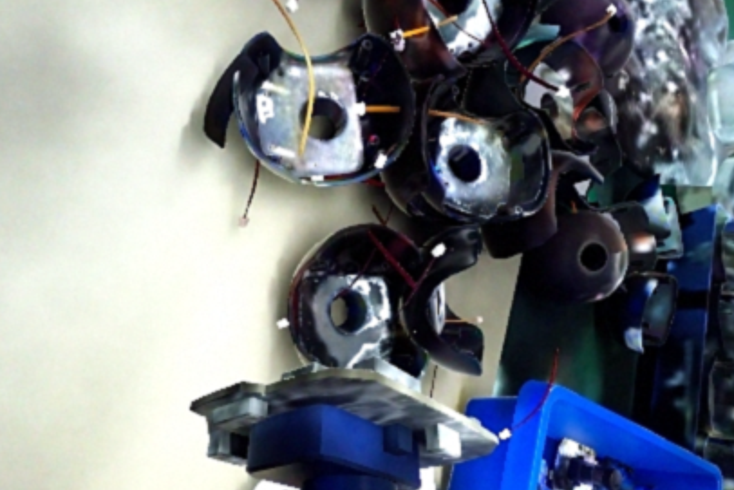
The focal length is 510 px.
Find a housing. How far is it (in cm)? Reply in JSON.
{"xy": [557, 259], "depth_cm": 38.5}
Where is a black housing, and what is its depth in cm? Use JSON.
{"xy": [333, 82], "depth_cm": 26.5}
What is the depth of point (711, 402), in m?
0.51
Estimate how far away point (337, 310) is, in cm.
28.7
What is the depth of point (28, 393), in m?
0.20
